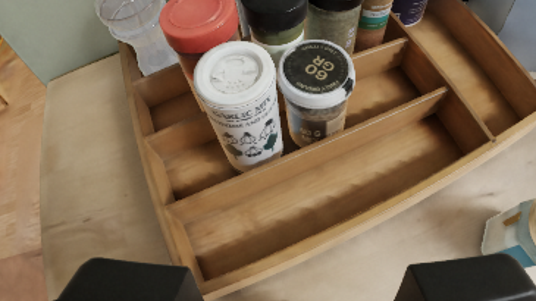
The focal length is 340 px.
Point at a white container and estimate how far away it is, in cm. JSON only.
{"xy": [241, 100], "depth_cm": 18.8}
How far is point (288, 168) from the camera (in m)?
0.261
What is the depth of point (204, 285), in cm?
20.4
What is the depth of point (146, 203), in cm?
28.5
